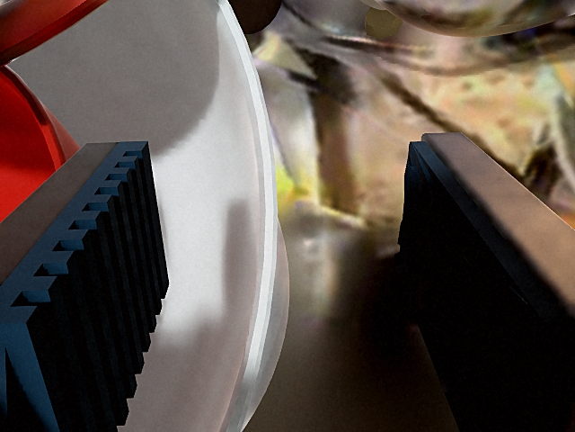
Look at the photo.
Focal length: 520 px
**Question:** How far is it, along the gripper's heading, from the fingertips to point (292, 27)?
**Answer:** 22 cm.

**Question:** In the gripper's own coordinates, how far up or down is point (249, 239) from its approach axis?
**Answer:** 3 cm down.

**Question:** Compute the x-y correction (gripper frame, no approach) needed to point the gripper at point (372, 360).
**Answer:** 4 cm right; 12 cm down.

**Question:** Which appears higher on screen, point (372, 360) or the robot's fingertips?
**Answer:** The robot's fingertips.

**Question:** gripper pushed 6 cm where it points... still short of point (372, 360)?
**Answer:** Yes.

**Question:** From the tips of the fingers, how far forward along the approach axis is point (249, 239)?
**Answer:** 5 cm.

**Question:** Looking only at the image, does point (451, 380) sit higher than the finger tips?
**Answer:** No.

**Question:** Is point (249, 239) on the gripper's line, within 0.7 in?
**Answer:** No.

